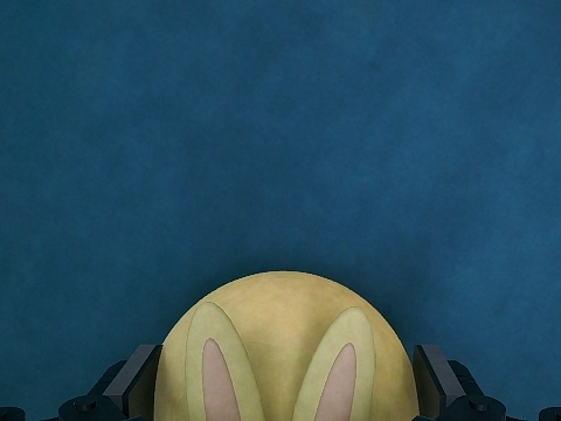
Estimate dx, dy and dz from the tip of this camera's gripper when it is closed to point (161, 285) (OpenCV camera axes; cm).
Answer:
(-4.8, -2.2, 3.9)

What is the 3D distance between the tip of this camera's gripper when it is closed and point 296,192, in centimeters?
6.5

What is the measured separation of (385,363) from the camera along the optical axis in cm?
16.8

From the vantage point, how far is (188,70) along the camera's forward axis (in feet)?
0.708

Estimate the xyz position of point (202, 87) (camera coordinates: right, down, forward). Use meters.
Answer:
(-0.028, -0.044, 0.216)

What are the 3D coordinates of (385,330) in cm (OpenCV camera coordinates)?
(3.2, 3.6, 18.0)

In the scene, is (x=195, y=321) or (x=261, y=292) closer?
(x=195, y=321)

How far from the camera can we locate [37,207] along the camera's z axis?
22.6cm

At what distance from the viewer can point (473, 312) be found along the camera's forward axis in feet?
0.739

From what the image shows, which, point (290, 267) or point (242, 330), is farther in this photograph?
point (290, 267)

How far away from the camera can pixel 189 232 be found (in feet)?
0.739

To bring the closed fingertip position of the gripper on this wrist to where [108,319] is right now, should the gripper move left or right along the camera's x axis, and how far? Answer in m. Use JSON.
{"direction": "left", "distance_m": 0.068}

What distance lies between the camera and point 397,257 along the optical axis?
0.223 meters

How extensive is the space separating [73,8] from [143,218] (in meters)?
0.077

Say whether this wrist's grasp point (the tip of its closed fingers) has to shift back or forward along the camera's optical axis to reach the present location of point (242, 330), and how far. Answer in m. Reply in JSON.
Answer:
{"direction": "back", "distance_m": 0.026}

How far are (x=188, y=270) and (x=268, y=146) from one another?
0.182 ft

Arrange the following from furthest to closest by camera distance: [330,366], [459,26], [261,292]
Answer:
1. [459,26]
2. [261,292]
3. [330,366]

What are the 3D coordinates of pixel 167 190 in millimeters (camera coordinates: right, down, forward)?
(-41, -7, 223)

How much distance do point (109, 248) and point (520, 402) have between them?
0.553ft

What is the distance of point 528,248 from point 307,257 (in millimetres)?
83

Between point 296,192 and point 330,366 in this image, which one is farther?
point 296,192

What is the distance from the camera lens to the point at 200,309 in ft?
0.488

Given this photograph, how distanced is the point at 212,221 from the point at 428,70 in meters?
0.096

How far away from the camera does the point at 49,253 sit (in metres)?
0.229

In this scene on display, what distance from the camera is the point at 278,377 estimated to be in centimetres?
15.5

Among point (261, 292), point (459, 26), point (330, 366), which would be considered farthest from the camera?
point (459, 26)

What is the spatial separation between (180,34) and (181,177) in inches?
1.99
